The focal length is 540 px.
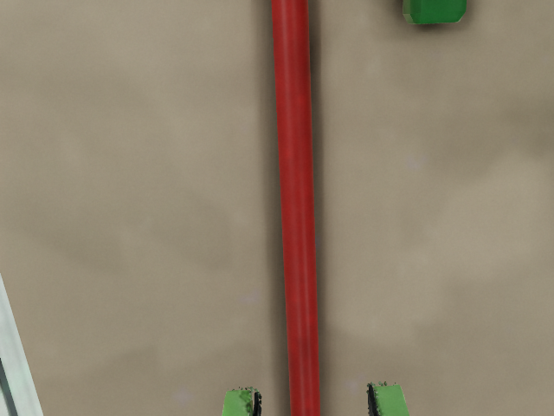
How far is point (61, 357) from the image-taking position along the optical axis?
0.679 ft

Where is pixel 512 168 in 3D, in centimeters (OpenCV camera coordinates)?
(7.9, -1.3, 18.3)

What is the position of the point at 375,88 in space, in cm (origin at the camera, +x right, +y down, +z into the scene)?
(3.2, -3.9, 17.7)

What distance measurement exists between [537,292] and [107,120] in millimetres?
162

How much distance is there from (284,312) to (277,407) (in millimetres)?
41

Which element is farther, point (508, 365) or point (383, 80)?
point (508, 365)

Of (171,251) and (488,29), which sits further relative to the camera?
(171,251)

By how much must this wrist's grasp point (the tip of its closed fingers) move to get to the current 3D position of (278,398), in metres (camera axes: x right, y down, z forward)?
(-0.010, 0.014, 0.059)

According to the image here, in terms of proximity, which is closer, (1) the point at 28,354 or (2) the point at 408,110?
(2) the point at 408,110

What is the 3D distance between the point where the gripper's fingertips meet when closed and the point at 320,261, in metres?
0.059

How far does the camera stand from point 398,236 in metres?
0.190

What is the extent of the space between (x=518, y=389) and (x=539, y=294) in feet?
0.129

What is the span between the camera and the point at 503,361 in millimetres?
202

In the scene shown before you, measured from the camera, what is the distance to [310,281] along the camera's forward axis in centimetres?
18.4

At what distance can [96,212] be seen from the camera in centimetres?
19.1

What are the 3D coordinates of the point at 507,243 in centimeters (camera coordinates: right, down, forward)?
(8.1, 1.2, 19.0)

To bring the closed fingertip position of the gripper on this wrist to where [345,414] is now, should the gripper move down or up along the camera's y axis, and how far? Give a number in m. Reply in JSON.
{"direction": "down", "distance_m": 0.021}

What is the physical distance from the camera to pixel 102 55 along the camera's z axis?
17.6 cm

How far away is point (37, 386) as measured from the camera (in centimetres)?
21.1

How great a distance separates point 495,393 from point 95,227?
0.161 m

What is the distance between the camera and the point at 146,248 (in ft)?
0.637

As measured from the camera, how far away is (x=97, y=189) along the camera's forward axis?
7.43 inches

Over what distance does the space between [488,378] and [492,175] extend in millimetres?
78

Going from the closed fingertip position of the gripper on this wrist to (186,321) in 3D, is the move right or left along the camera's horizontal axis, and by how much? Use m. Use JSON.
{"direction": "left", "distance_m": 0.044}

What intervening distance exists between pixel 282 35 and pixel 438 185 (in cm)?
7.3
